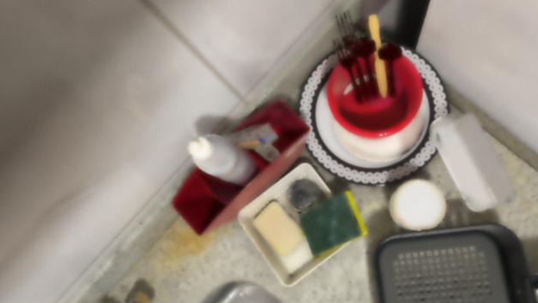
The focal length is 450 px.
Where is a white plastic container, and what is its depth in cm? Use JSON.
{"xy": [462, 141], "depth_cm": 67.8}
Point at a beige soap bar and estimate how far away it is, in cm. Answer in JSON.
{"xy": [279, 234], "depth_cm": 78.0}
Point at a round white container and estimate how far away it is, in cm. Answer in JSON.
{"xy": [419, 195], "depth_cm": 68.0}
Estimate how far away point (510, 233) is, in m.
0.644
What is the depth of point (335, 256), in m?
0.774
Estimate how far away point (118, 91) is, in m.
0.460
